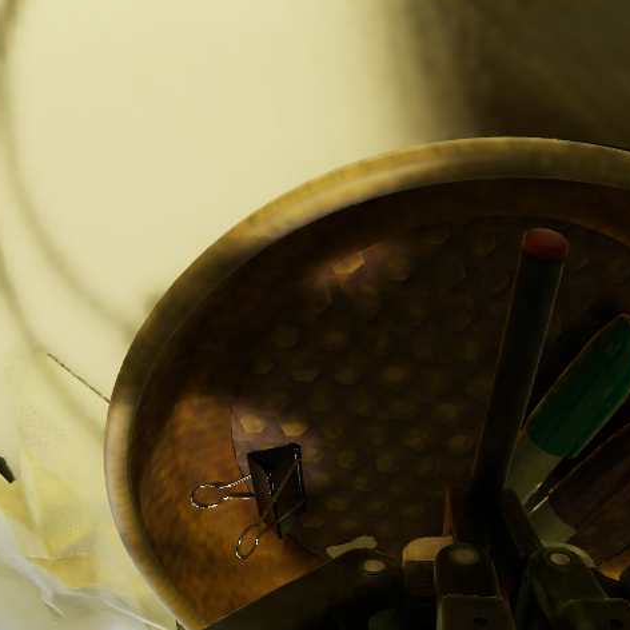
Prompt: Estimate how far from the lens the black binder clip at column 275, row 486 is. Measure in centimetres. Round it. Digits only.
Response: 22

Prompt: Which has more distance from the camera: the pen at column 542, row 270 or the green capped marker at column 609, row 359?
Response: green capped marker

Prompt: Next, the distance between the spot at pixel column 56, row 214 and the black binder clip at column 275, row 486. Measure in centimetres. Round it. Digits only.
Response: 12

Prompt: If I'm looking through this camera, how far away is the spot at pixel column 80, row 387? Measure in centimetres. Round it. Digits only.
Response: 23

Prompt: Does the spot at pixel column 175, row 319 appear closer to the camera than the spot at pixel column 385, row 119 in this picture? (yes/no)
Response: yes

Prompt: Is the spot at pixel column 342, row 374 nearer than 9 centimetres to the camera or not? (yes/no)
Response: no

